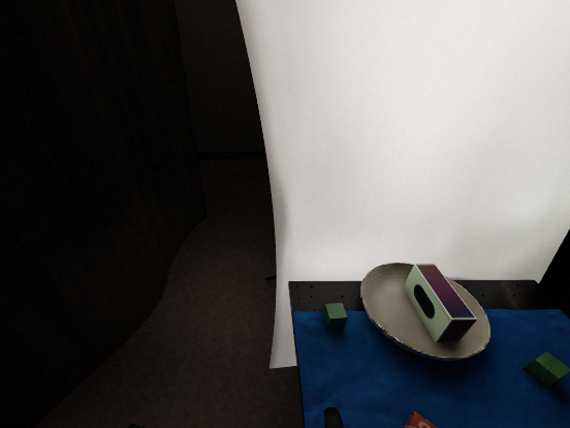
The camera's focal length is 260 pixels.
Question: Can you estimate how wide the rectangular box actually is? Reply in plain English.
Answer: A gripper closing on the rectangular box needs an opening of about 7.2 cm.

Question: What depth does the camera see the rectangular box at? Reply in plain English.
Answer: The depth of the rectangular box is 43.9 cm.

